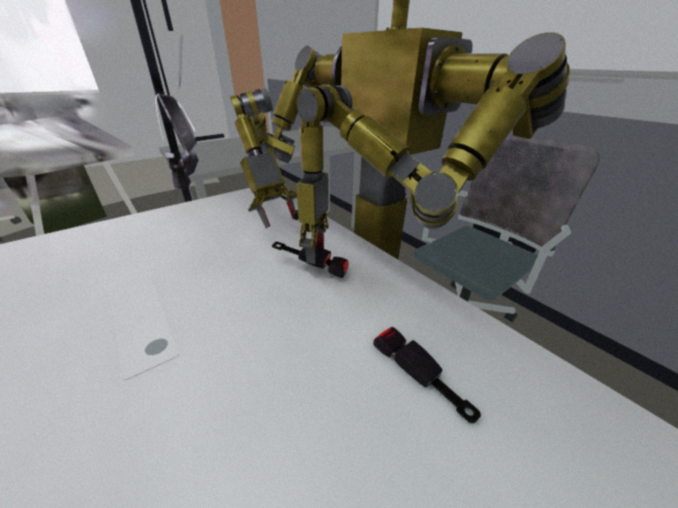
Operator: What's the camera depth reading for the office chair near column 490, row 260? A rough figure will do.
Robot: About 54 inches.
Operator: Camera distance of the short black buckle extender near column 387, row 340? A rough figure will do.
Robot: About 22 inches.
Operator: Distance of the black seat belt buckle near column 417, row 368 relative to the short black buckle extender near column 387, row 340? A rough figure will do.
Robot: About 3 inches.
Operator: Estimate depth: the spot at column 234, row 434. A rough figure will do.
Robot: About 18 inches.
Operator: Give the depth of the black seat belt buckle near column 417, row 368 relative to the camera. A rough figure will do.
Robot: About 21 inches.
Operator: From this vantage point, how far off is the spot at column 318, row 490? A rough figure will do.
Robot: About 16 inches.
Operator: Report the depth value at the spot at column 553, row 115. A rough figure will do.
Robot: About 25 inches.
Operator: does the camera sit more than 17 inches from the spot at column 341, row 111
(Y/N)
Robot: Y.
